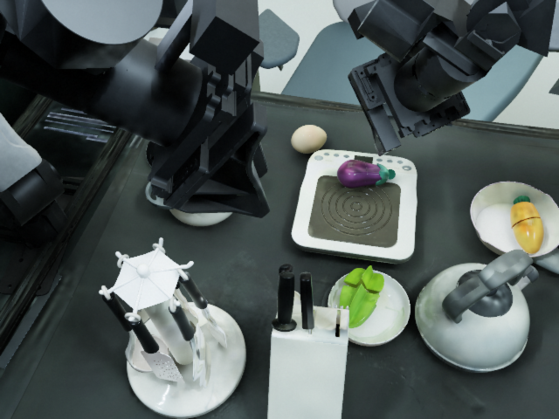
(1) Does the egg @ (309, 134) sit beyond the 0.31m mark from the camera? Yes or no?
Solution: yes
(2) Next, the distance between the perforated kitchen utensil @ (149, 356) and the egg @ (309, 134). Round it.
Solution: I get 0.40m.
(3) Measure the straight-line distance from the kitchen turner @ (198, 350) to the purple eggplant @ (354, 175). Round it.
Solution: They're about 0.31m apart.
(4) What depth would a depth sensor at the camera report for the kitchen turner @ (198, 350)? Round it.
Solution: The depth is 0.53m.
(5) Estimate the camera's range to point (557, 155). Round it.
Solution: 0.78m from the camera.
